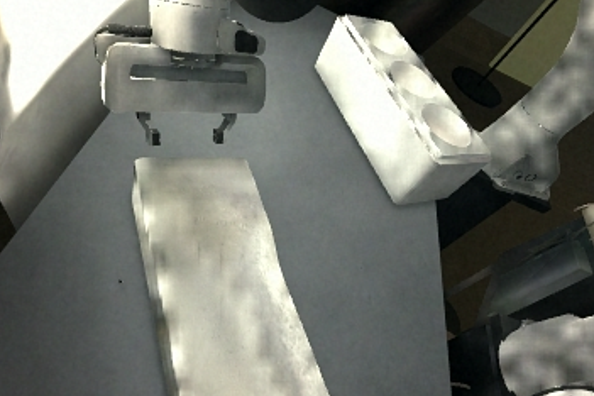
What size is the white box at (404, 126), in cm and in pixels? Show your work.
True size: about 41.2 cm
Edges: (331, 29), (453, 191)
Apparent size = sqrt((453 - 331)^2 + (191 - 29)^2) = 203 px
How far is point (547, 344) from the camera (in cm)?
52.4
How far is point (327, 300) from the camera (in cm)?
54.2
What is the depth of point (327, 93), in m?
0.825
